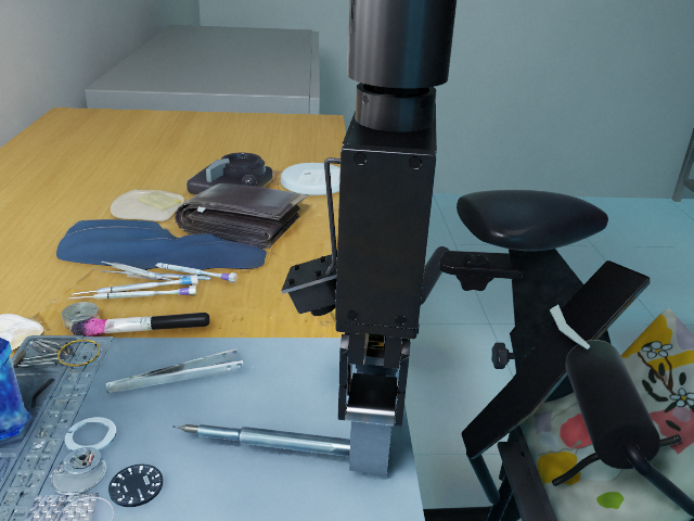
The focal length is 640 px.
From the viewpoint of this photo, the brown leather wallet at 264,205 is 693mm away.
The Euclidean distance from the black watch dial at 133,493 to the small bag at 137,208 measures 412mm.
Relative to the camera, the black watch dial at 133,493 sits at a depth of 385mm.
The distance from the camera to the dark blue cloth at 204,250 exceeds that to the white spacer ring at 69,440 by 237mm.
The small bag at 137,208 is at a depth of 728mm.
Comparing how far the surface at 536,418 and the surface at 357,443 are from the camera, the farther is the surface at 536,418.
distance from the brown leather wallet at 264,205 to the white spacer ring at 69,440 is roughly 339mm
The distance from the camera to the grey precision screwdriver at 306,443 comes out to 405mm.
